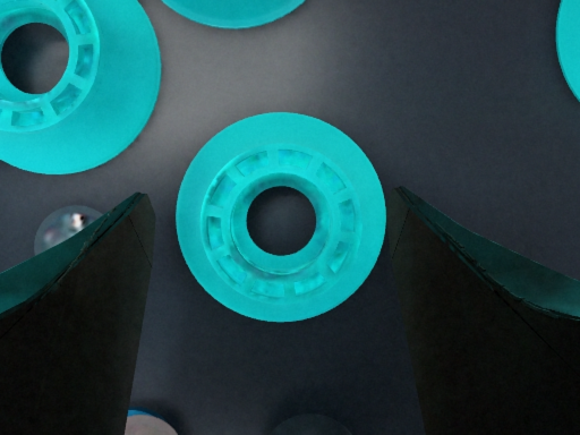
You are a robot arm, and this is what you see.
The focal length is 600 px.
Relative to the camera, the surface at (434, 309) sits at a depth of 11.5 cm.
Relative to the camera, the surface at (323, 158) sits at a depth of 15.3 cm.
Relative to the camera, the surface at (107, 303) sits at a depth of 11.5 cm.
